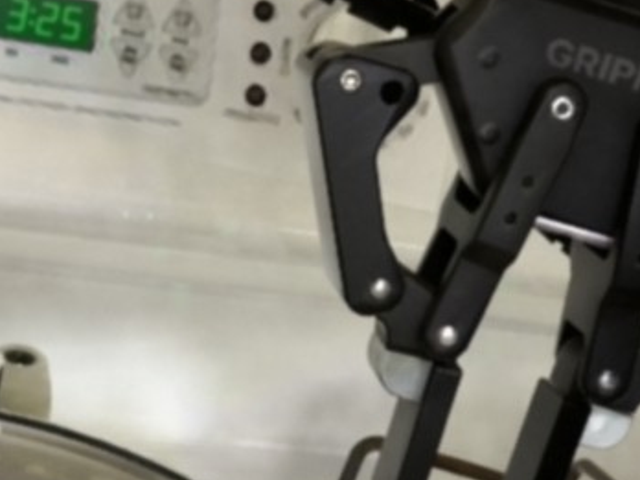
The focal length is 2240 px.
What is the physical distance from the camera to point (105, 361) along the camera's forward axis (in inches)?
38.31

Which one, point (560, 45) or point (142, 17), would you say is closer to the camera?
point (560, 45)

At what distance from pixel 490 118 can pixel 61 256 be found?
0.47 meters

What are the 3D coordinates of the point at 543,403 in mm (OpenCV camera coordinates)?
(53, 39, 527)

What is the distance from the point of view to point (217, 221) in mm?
923

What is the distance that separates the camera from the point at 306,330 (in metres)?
1.00

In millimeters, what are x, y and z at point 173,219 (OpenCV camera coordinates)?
(-60, -8, 917)

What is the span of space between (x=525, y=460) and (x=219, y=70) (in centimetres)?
42.7

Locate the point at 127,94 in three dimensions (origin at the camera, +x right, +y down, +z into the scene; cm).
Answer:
(-7.8, -5.9, 91.3)

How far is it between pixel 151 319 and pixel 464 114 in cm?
49.2

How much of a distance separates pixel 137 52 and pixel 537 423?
1.397ft

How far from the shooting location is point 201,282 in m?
0.97

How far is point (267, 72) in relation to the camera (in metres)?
0.93

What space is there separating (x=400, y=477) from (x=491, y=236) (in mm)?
61

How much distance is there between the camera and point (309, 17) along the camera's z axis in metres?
0.94

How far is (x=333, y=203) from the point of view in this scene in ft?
1.62

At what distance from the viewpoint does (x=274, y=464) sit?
1.01 m

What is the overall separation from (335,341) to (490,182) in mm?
505

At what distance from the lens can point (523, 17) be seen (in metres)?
0.49
